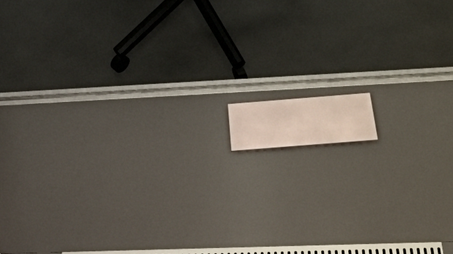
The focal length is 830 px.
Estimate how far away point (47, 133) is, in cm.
154.5
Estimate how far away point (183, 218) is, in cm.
144.3
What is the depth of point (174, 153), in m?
1.50
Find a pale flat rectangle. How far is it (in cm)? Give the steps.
Location: (250, 120)
Edges: (229, 127), (374, 116)
Size in pixels = √((374 − 229)² + (127 − 116)²) = 145 px
True size ≈ 25.9 cm
Distance = focal length × true size / size in pixels = 830 × 25.9 / 145 = 148.3 cm
